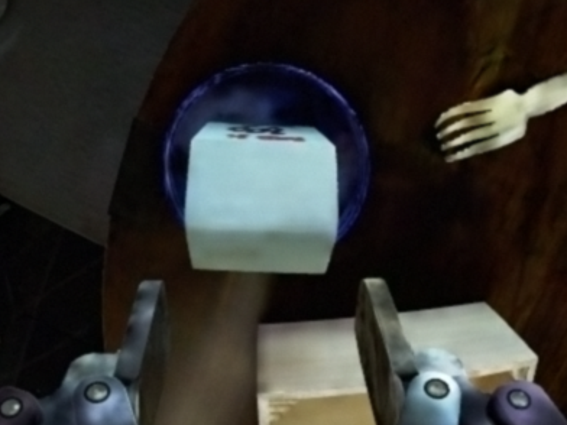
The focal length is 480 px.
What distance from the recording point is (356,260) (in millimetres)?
244

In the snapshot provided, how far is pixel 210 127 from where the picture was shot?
194 millimetres

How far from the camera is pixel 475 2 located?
0.212 meters

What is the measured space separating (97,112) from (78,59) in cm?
11.6

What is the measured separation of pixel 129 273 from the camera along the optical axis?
23.8cm

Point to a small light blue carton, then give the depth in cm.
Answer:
[256, 187], 15.9 cm

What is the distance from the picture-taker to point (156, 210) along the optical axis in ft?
0.753

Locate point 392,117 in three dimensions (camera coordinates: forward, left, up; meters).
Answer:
(0.225, -0.054, 0.046)

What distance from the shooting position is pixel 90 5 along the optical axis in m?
0.842

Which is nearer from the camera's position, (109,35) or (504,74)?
(504,74)

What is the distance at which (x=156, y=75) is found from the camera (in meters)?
0.212

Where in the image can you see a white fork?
[543,96]

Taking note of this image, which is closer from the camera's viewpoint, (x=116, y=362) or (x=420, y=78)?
(x=116, y=362)

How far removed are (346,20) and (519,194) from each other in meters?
0.132

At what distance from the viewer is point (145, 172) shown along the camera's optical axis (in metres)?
0.224

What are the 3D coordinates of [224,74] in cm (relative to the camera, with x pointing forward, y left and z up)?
(19.9, 2.5, 6.0)

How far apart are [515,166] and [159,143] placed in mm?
186

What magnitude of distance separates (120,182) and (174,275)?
5.5cm
